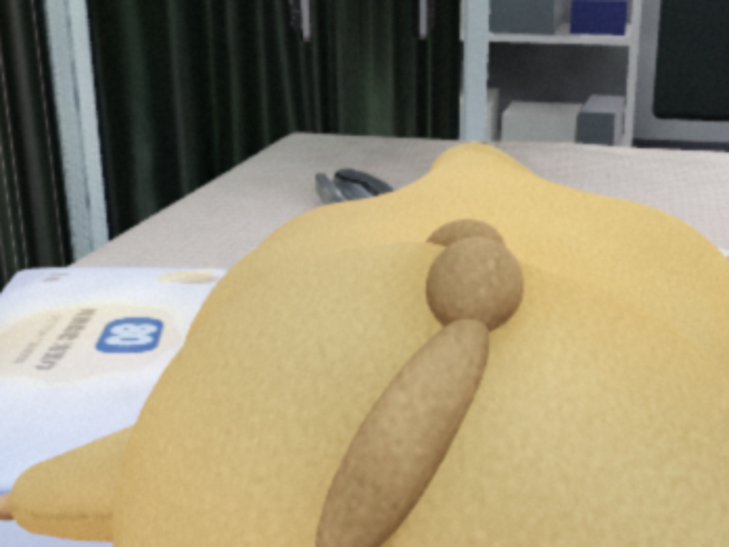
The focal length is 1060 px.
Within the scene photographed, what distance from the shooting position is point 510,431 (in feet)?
0.356

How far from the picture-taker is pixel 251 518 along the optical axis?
0.111m

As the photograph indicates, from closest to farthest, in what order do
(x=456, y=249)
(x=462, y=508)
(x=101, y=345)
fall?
1. (x=462, y=508)
2. (x=456, y=249)
3. (x=101, y=345)

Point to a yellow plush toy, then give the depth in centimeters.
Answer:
(542, 477), 10.6 centimeters

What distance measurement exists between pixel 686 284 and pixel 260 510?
0.109 meters

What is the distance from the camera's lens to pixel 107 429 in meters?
0.355

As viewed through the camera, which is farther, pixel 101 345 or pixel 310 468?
pixel 101 345

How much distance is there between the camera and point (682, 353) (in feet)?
0.411

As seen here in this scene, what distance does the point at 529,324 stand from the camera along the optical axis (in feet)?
0.395

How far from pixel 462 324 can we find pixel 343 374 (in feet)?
0.047

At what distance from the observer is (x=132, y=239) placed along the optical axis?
81.2cm

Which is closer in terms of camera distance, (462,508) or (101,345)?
(462,508)

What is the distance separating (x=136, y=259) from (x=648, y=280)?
0.618m

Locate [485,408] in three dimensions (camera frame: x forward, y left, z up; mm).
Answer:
(110, -13, -14)

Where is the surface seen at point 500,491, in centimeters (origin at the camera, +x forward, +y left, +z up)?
(10.5, -1.4, -2.2)

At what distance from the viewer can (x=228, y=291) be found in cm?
19.9

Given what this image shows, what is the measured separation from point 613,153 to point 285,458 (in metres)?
0.999

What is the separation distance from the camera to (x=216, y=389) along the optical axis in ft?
0.411
